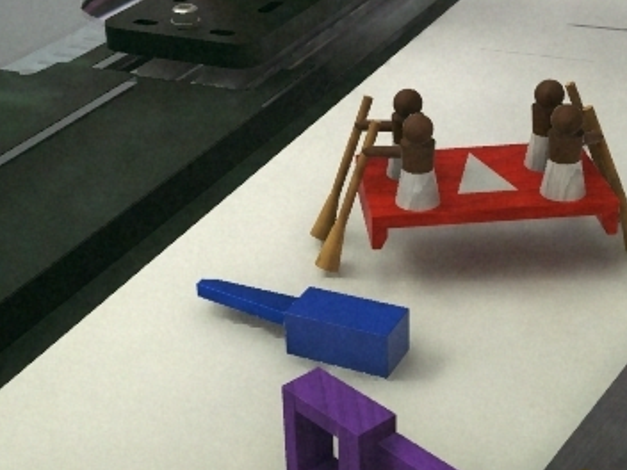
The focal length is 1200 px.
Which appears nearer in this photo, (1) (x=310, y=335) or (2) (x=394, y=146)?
(1) (x=310, y=335)

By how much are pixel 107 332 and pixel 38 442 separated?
0.047 metres

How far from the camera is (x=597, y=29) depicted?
0.509 metres

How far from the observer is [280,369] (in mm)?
292

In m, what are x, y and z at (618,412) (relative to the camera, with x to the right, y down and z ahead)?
(0.064, 0.037, 0.258)

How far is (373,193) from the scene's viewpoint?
1.059 feet

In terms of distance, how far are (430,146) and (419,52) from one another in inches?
7.61

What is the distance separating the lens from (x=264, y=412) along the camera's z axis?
10.92 inches

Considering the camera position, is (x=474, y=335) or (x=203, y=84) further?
(x=203, y=84)

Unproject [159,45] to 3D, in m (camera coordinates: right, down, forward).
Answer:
(-0.059, -0.073, 0.459)

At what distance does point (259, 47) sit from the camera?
0.449 m

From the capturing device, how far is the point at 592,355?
0.294 meters

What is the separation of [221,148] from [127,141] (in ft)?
0.109

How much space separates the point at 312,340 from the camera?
0.957 feet

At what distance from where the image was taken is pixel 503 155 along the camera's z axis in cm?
34.1

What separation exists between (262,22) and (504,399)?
231 mm

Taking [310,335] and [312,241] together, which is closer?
[310,335]
